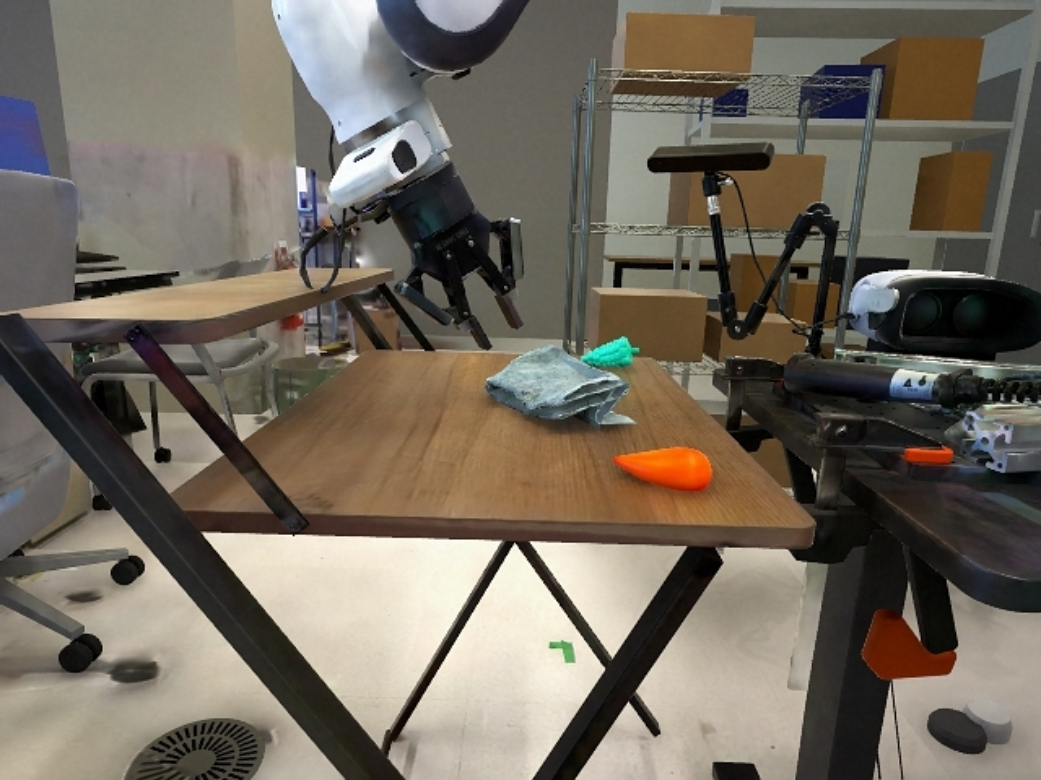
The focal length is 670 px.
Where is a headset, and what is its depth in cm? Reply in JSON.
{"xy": [937, 307], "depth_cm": 81.4}
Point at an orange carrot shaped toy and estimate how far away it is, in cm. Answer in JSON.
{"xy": [685, 475], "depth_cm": 49.8}
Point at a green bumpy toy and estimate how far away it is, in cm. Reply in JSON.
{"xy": [620, 355], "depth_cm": 94.0}
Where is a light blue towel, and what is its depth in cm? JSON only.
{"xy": [526, 377], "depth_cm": 73.0}
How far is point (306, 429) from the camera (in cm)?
63.2
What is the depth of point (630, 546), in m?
1.973
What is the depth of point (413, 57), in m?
0.485
